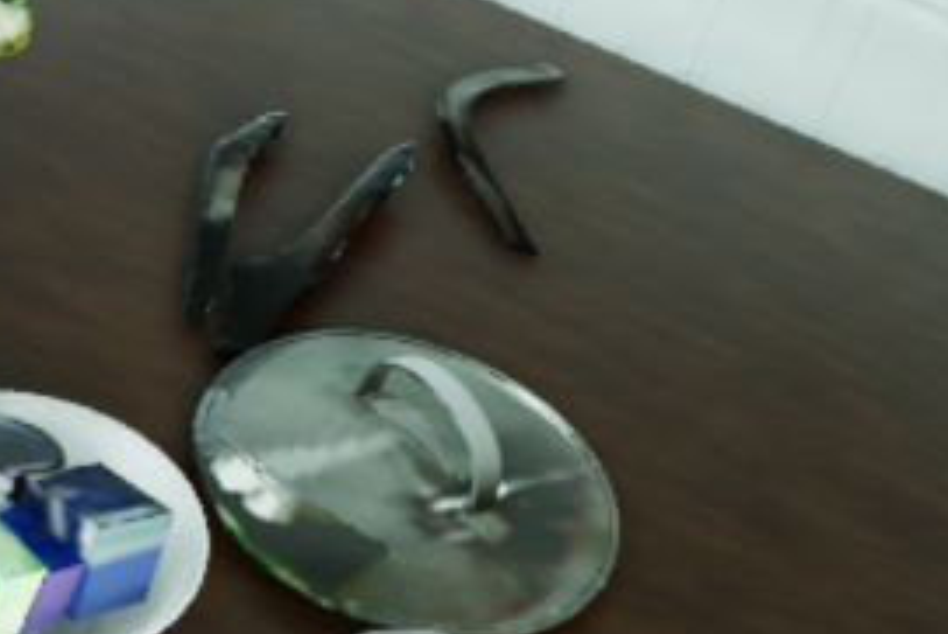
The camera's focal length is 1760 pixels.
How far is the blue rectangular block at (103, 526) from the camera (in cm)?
65.3
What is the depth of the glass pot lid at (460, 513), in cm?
75.5
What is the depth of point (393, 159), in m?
0.960
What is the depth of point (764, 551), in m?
0.817
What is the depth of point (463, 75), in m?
1.127
